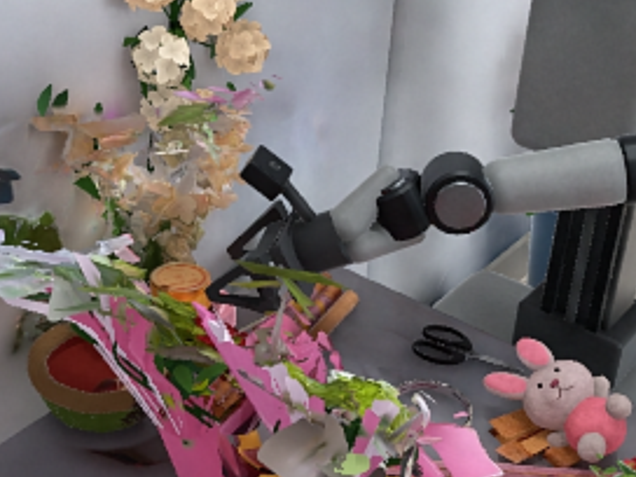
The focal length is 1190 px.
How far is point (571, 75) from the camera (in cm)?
138.8
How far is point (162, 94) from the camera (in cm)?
119.5
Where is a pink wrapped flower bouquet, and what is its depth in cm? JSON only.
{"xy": [146, 333], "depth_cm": 93.0}
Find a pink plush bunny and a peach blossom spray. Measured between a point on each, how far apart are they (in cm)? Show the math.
Pink plush bunny: pixel (578, 396), depth ≈ 109.9 cm
Peach blossom spray: pixel (167, 115), depth ≈ 115.4 cm
Difference in the image plane ≈ 46.4 cm
Depth difference = 115.4 − 109.9 = 5.5 cm
Total distance = √(difference in the image plane² + depth difference²) = √(46.4² + 5.5²) = 46.7 cm
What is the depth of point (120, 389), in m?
1.139
